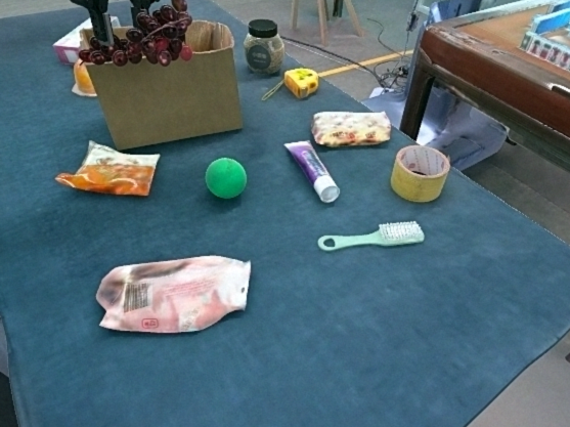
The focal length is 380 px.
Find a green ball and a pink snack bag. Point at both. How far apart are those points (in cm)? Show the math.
Green ball: pixel (222, 178), depth ~ 58.4 cm
Pink snack bag: pixel (145, 295), depth ~ 45.7 cm
Gap in the image plane ~ 17.0 cm
Depth gap = 58.4 - 45.7 = 12.7 cm
Straight-line distance = sqrt(gap in the image plane**2 + depth gap**2) = sqrt(17.0**2 + 12.7**2) = 21.2 cm
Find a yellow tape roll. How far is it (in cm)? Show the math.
Position in the image: (435, 173)
Edges: (394, 165), (445, 182)
Span in the image = sqrt((445 - 394)**2 + (182 - 165)**2) = 54 px
Physical span ~ 8.9 cm
Distance = focal length * physical span / span in the image = 380 * 8.9 / 54 = 62.6 cm
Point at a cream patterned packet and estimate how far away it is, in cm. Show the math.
Position in the image: (325, 130)
Edges: (311, 129), (389, 128)
Span in the image = sqrt((389 - 311)**2 + (129 - 128)**2) = 78 px
Physical span ~ 15.3 cm
Distance = focal length * physical span / span in the image = 380 * 15.3 / 78 = 74.5 cm
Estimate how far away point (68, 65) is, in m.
0.885
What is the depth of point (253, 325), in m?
0.483
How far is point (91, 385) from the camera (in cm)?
42.2
